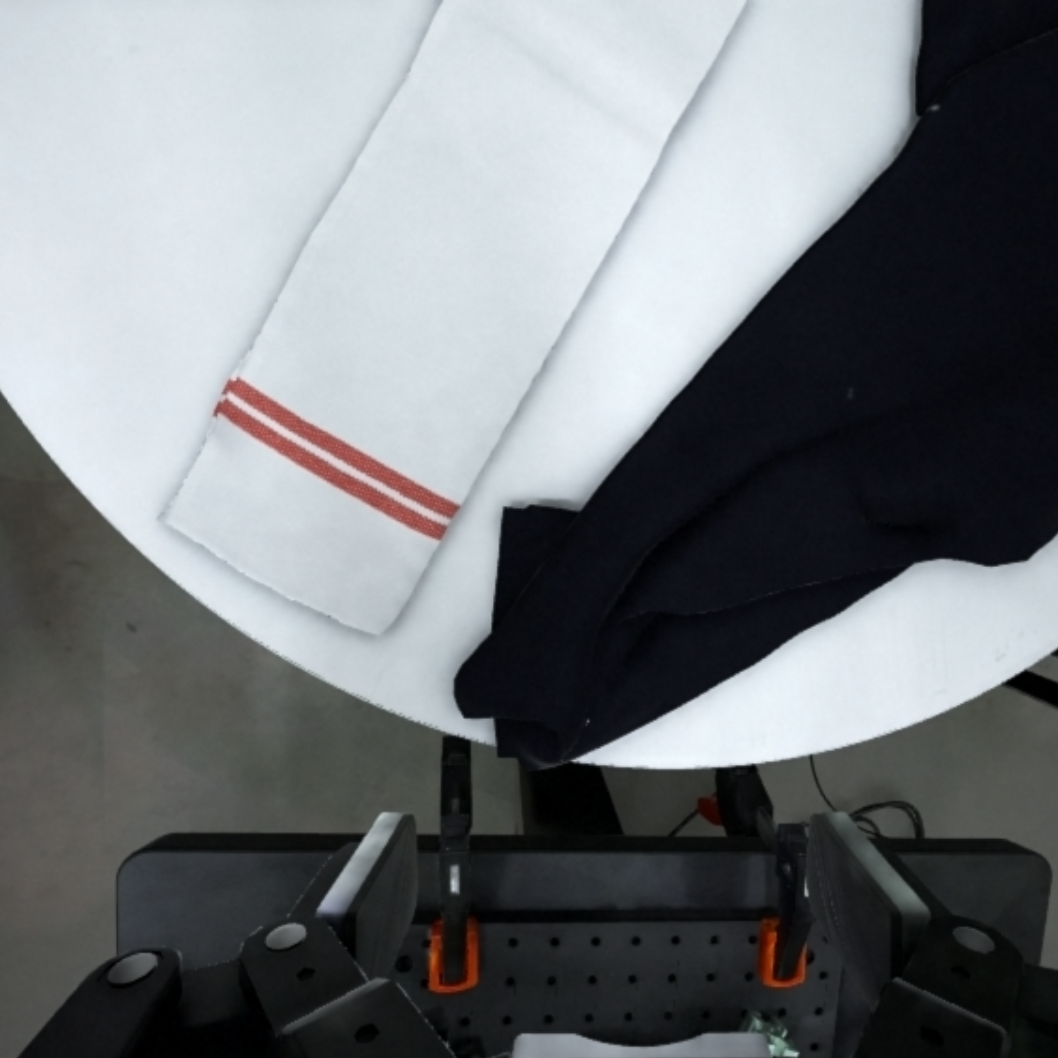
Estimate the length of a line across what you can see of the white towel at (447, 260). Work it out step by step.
Physical size: about 14.0 cm
Edges: (335, 197), (564, 326)
Size in the image = sqrt((564 - 335)^2 + (326 - 197)^2) = 263 px
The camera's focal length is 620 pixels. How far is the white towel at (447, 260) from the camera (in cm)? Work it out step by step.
Depth = focal length * physical size / size in the image = 620 * 14.0 / 263 = 33.0 cm
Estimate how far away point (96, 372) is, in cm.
33.5
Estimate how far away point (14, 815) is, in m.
1.06
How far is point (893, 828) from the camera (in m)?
1.27
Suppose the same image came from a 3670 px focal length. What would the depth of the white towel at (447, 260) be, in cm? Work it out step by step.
Depth = focal length * physical size / size in the image = 3670 * 14.0 / 263 = 195.4 cm
